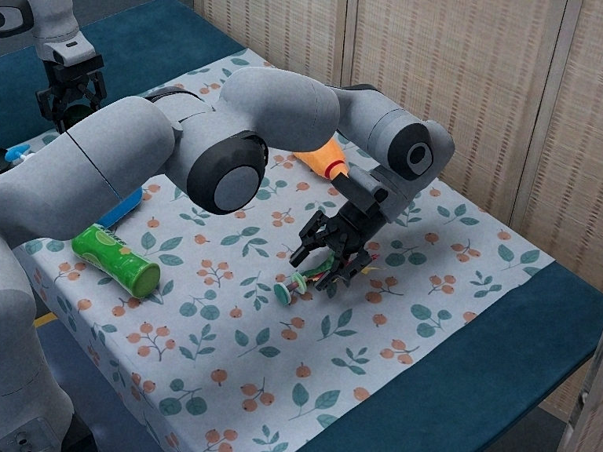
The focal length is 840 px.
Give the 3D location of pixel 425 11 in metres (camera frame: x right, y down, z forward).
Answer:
(0.254, -0.440, 1.730)

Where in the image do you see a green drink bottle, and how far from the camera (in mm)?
(115, 254), 1437 mm

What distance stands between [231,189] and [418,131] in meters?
0.410

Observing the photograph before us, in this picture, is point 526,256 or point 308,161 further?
point 308,161

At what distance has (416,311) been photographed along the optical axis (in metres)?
1.430

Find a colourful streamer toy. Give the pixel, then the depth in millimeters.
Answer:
(282, 291), 1413 millimeters

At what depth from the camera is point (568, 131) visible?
164.5cm

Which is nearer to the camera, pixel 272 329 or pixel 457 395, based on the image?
pixel 457 395

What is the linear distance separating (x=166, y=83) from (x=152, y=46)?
0.534ft

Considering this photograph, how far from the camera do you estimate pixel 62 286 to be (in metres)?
1.466

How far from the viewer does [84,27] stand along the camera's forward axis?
2.090 metres

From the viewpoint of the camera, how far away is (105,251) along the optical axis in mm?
1446

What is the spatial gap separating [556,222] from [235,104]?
0.928m

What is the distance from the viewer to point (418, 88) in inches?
72.72

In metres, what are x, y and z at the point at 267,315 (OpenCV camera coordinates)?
(-0.057, 0.151, 1.421)

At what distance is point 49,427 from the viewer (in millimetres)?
1179

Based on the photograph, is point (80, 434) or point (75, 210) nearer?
point (75, 210)

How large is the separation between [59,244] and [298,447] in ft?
1.979

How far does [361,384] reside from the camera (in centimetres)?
132.1
